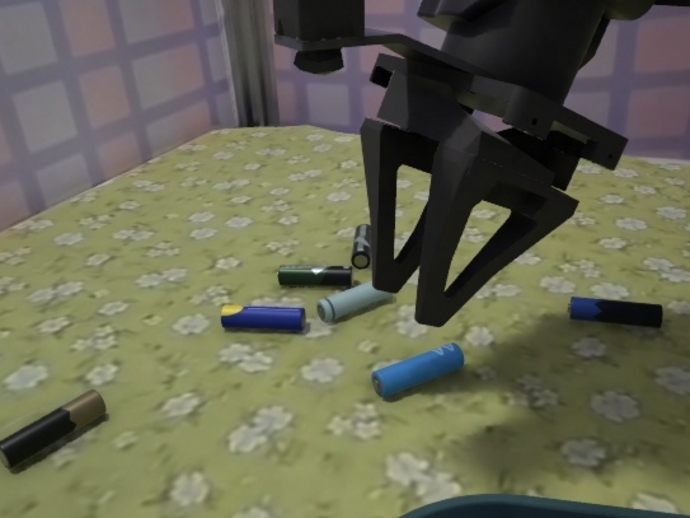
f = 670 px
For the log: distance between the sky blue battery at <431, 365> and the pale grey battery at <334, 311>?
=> about 8.0 centimetres
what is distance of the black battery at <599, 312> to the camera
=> about 38.0 centimetres
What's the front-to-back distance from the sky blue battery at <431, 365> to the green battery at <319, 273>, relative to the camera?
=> about 9.7 centimetres
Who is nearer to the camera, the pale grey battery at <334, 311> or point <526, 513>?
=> point <526, 513>
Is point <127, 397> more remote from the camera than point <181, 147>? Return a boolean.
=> false
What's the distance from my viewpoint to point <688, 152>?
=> about 68.3 centimetres
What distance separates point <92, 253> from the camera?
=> about 50.9 centimetres
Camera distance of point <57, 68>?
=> about 59.7 centimetres
